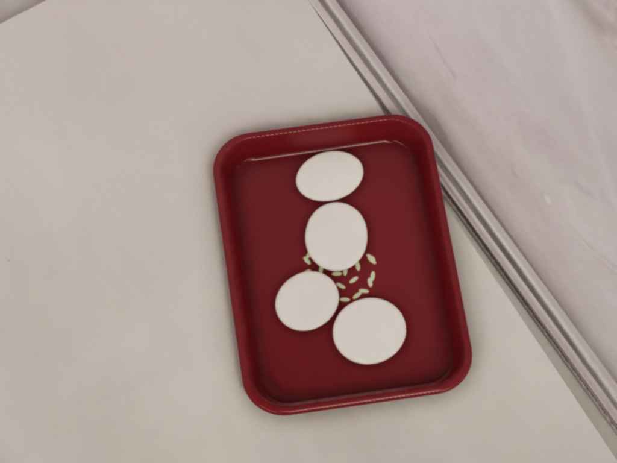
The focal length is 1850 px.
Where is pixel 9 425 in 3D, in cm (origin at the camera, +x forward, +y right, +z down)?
(143.2, -23.2, 15.0)

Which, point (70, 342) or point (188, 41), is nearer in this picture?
point (70, 342)

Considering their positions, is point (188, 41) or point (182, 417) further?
point (188, 41)

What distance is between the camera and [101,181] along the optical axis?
150.6cm

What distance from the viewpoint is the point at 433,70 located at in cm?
146.4

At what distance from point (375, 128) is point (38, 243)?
0.287m

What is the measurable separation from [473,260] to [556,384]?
0.120 metres

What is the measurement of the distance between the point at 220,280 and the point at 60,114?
0.650 feet

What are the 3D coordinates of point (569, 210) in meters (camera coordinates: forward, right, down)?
(1.355, 0.191, -0.015)

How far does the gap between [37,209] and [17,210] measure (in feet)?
0.053

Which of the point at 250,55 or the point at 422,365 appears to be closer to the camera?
the point at 422,365

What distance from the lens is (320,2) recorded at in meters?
1.576

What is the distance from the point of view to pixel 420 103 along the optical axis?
5.044 feet

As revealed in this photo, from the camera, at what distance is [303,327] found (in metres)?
1.455

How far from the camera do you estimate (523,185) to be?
1416mm

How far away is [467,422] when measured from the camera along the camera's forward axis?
56.50 inches

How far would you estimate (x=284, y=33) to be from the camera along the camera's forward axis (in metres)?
1.556
